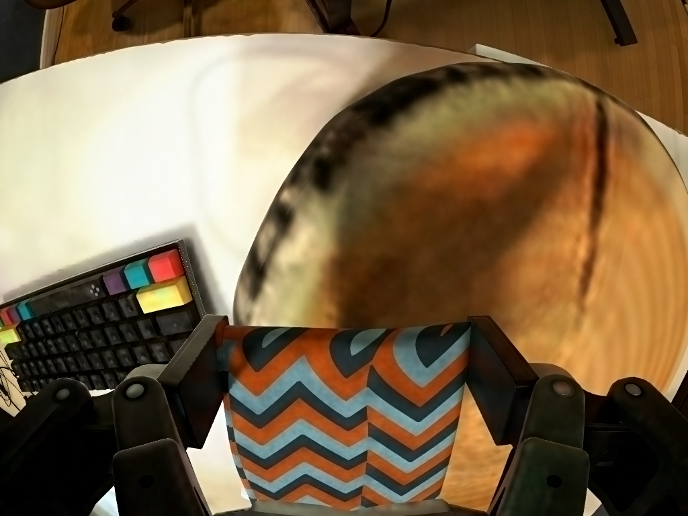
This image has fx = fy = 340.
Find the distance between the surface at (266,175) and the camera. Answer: 0.218 m
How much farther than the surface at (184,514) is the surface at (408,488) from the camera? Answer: 0.081 m
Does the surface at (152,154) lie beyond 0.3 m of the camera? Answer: No
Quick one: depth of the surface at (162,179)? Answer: 0.218 m
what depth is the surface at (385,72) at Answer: 0.198 m
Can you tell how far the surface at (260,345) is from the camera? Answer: 0.093 m
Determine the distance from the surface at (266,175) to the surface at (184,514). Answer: 0.208 m
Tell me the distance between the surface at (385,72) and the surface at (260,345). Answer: 0.185 m
